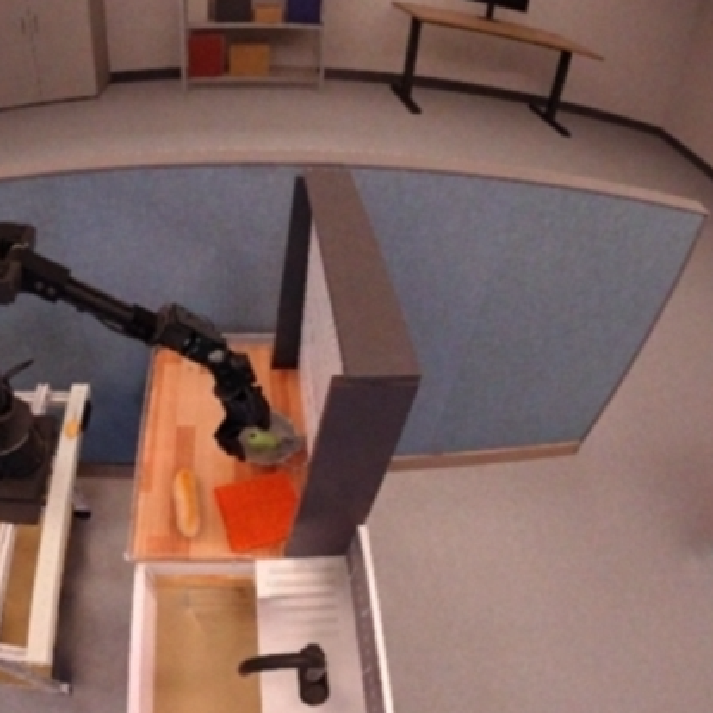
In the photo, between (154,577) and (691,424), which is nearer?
(154,577)

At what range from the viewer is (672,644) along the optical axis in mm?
1056

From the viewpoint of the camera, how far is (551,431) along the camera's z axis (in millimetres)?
1350

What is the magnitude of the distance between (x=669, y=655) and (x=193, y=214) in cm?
152.7

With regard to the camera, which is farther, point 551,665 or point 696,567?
point 696,567

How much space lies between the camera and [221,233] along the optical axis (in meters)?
0.783

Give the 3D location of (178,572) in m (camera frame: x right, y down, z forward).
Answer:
(-0.241, 0.303, 0.637)

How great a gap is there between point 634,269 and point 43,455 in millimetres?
1163

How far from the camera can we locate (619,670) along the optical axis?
1.006 m

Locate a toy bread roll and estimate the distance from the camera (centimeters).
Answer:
(186, 479), 66.0 centimeters

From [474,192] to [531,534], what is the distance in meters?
0.903

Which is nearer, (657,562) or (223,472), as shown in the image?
(223,472)

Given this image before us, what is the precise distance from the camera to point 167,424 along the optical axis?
0.745m

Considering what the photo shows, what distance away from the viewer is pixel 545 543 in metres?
1.243

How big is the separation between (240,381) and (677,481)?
1525mm

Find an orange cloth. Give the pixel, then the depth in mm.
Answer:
(247, 519), 656 mm

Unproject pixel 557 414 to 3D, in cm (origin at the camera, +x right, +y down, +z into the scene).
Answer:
(54.0, 15.1, 129.7)

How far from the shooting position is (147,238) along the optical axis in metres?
0.761

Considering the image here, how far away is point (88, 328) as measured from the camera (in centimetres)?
85.7
